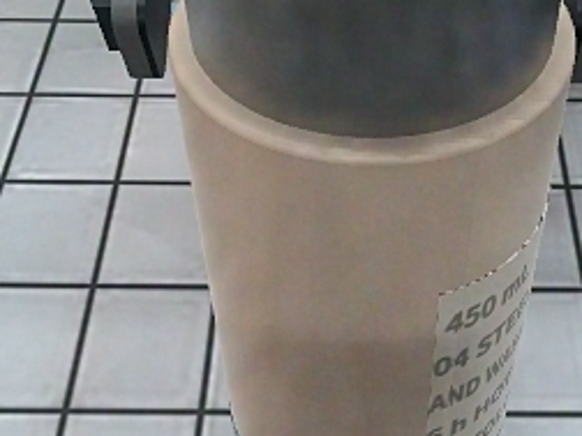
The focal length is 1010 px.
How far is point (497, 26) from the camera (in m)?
0.133
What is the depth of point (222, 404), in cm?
28.7
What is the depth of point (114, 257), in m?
0.322
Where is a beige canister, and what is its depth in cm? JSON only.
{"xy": [333, 178], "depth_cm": 14.3}
